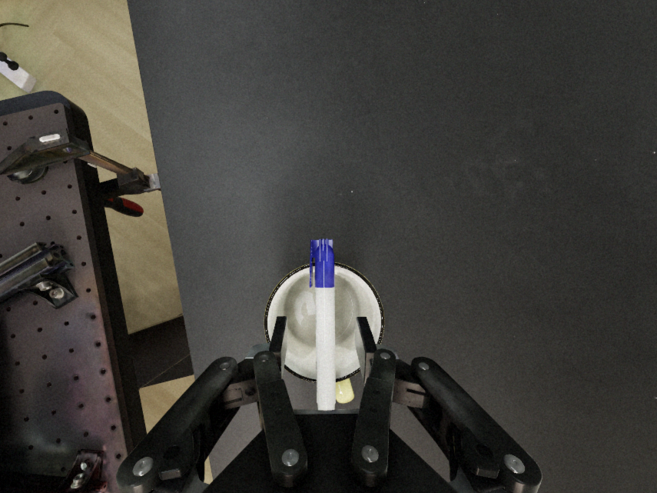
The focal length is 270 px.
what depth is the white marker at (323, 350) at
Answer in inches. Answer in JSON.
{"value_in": 7.9}
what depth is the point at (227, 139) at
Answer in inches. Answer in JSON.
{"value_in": 12.3}
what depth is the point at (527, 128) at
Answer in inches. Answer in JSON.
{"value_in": 13.1}
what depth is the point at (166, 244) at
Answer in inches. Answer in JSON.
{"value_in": 40.4}
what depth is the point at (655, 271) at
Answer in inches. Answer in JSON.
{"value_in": 12.9}
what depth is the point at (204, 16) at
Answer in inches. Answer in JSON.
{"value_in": 12.7}
